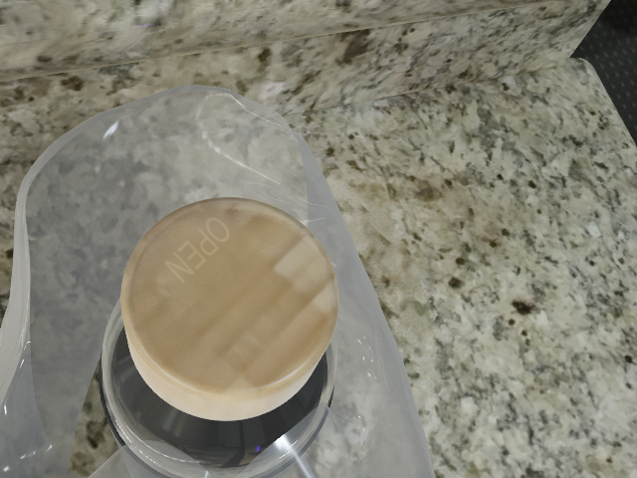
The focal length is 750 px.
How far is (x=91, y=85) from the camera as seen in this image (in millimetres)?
384

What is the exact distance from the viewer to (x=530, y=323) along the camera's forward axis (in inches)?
17.20

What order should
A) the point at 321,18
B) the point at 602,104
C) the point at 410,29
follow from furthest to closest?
the point at 602,104
the point at 410,29
the point at 321,18

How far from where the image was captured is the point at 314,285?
0.174 metres

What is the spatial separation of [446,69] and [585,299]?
16.7 cm

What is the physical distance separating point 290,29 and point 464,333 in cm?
19.3

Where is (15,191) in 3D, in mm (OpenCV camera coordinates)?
(-169, -26, 419)

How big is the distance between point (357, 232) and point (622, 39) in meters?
1.645

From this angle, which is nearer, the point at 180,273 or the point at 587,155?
the point at 180,273

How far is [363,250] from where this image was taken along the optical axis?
1.440 feet

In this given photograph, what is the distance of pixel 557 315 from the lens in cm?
44.2

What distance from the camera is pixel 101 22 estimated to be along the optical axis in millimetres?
340

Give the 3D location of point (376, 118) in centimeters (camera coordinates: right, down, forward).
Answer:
(3.7, -7.8, 48.1)

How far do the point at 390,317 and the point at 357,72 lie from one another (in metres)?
0.148

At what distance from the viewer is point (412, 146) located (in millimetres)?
476

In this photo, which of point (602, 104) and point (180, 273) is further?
point (602, 104)

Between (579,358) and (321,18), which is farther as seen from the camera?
(579,358)

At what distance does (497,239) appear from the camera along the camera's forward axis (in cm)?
45.7

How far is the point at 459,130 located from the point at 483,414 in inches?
7.24

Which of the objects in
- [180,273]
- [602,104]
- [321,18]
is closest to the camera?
[180,273]

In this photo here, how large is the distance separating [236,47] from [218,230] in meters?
0.229

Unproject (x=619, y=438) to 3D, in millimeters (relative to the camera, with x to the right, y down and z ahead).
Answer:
(167, 111, 415)

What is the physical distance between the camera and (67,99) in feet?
1.274
